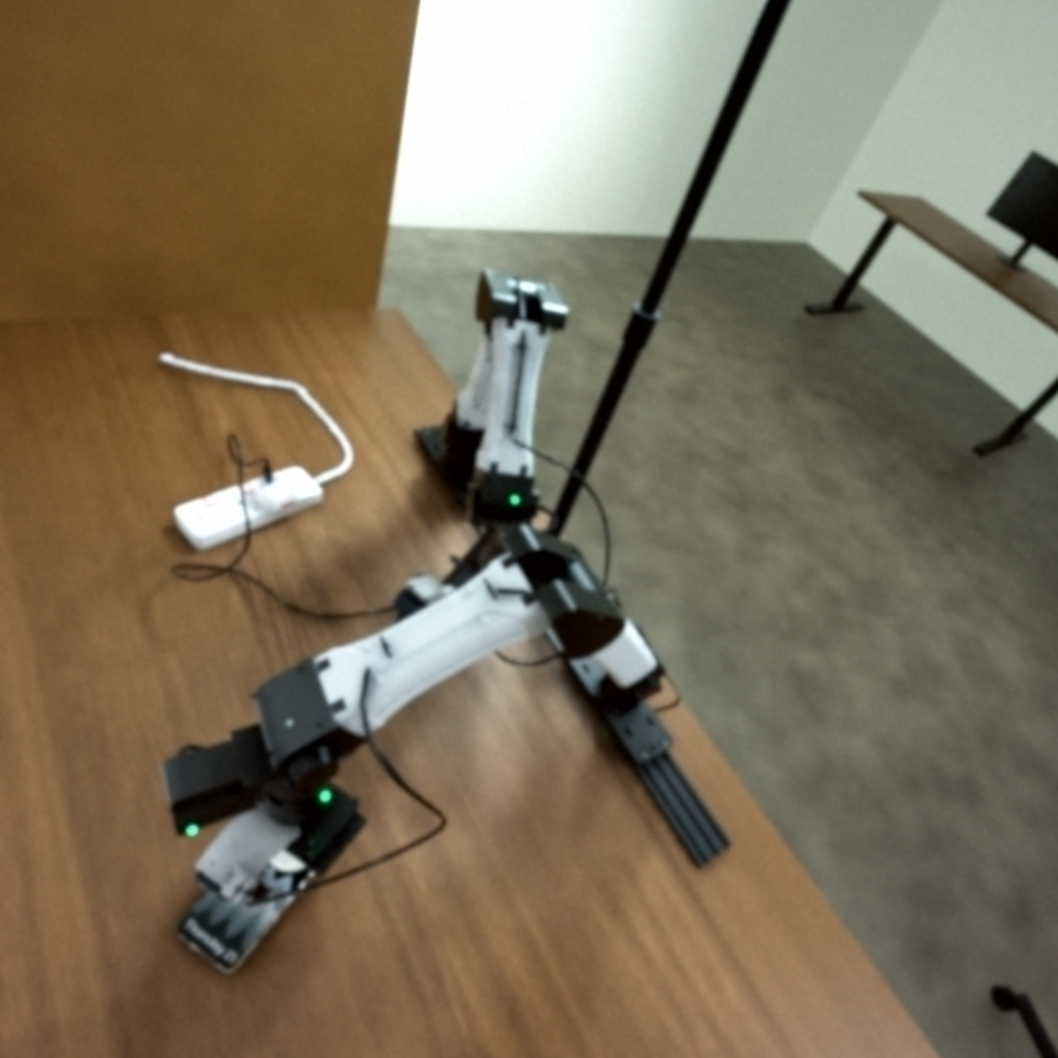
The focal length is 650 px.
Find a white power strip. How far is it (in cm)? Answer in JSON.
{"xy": [223, 516], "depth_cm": 91.7}
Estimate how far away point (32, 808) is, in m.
0.66
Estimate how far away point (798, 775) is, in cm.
189.7
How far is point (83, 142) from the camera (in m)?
0.95
